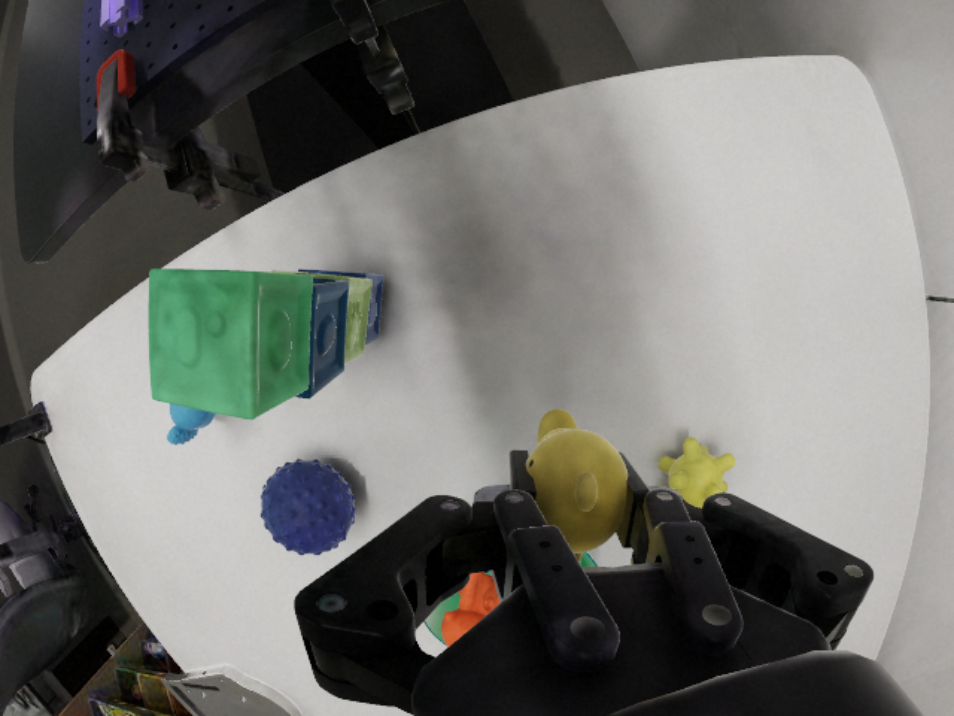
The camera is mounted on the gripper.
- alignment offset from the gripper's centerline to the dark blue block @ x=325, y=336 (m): 0.11 to the left; 0.05 up
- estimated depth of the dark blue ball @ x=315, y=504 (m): 0.30
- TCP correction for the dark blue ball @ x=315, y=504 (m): 0.17 to the left; 0.09 down
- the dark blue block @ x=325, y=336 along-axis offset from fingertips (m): 0.05
